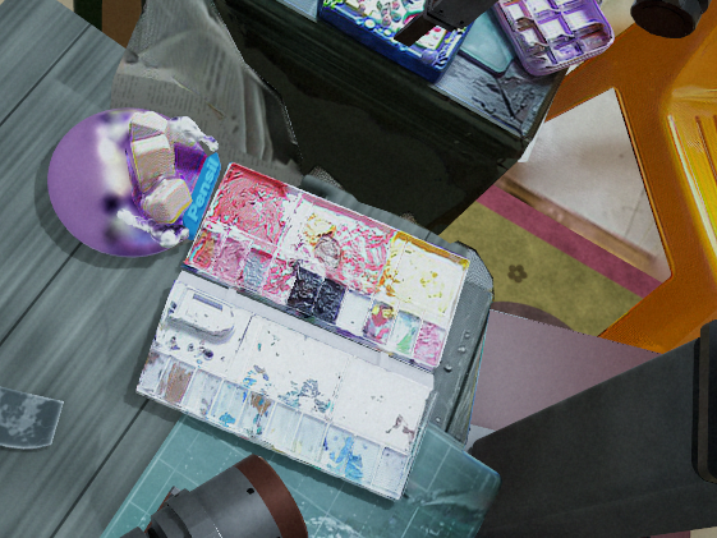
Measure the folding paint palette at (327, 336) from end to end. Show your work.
Physical span ~ 29.2 cm
Endpoints: (179, 276), (433, 380)
Span in pixels = sqrt((433 - 179)**2 + (380 - 276)**2) = 274 px
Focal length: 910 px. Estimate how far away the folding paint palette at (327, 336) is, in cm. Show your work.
Depth = focal length * physical span / span in pixels = 910 * 29.2 / 274 = 97.0 cm
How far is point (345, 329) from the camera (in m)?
0.959
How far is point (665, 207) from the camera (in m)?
1.539
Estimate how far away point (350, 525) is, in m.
0.898
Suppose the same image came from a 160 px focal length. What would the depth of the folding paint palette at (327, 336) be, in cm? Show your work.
Depth = focal length * physical span / span in pixels = 160 * 29.2 / 274 = 17.1 cm
